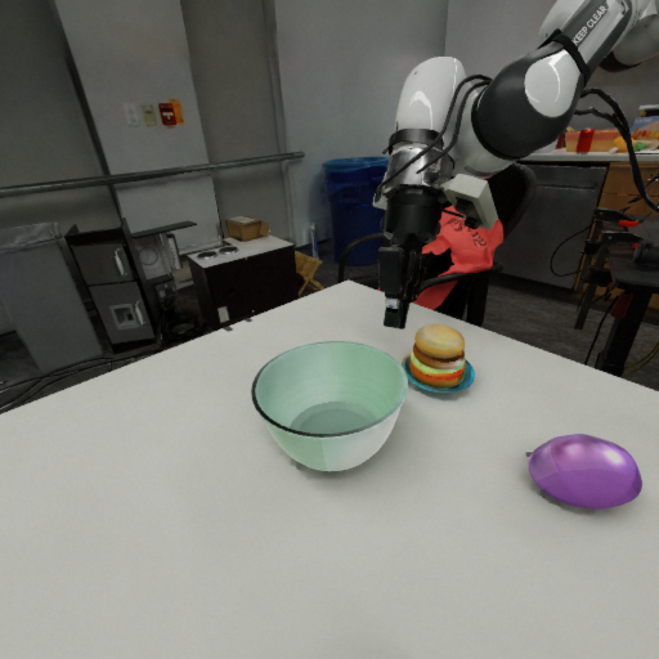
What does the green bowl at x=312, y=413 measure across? 6.2 in
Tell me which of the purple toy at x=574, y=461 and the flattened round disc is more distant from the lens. the flattened round disc
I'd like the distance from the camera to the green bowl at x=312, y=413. 17.6 in
